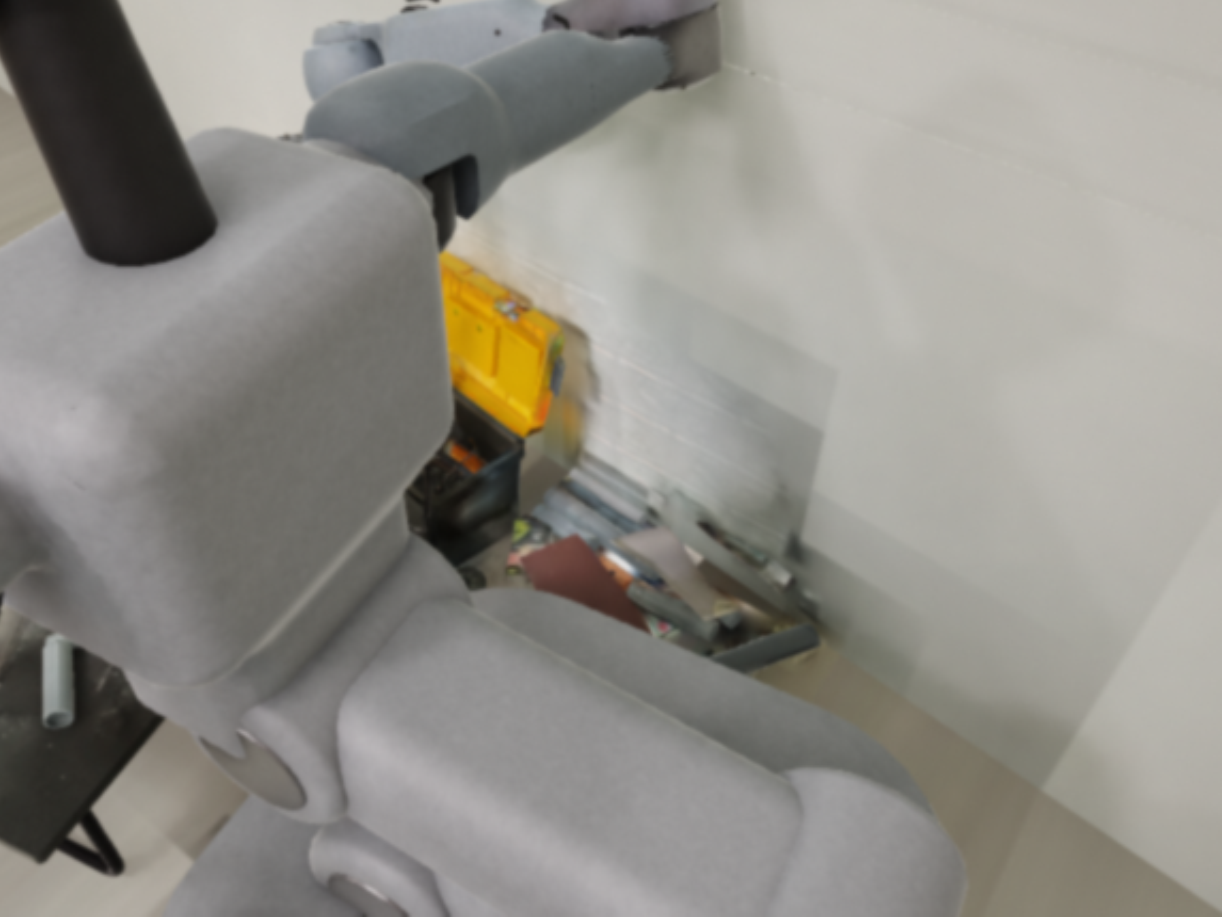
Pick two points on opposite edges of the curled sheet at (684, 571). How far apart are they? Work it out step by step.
Real size: about 17.5 cm
Edges: (636, 531), (732, 611)
Apparent size = sqrt((732 - 636)^2 + (611 - 531)^2) = 125 px
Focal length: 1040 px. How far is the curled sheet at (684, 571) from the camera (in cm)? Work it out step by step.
Distance from the camera = focal length * real size / apparent size = 1040 * 17.5 / 125 = 145.6 cm
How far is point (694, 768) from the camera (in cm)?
71.6
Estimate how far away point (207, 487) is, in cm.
52.6
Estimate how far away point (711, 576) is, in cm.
142.8
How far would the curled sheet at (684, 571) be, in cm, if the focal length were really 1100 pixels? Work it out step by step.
Distance from the camera = focal length * real size / apparent size = 1100 * 17.5 / 125 = 154.0 cm
